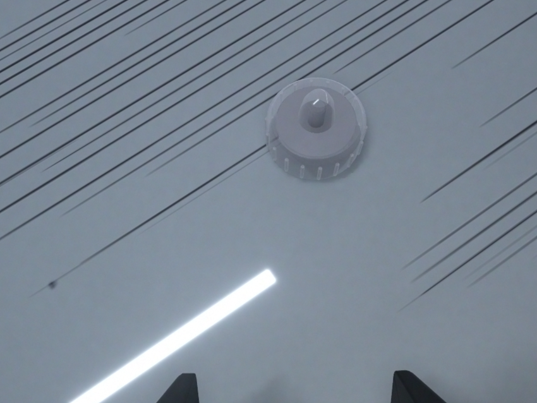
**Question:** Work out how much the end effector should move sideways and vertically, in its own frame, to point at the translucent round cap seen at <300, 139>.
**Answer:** Right: 0.5 cm, up: 3.0 cm.

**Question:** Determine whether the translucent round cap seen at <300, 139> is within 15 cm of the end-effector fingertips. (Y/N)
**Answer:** Y.

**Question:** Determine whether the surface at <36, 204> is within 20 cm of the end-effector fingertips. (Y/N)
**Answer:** Y.

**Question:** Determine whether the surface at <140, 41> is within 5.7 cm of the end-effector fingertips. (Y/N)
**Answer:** N.

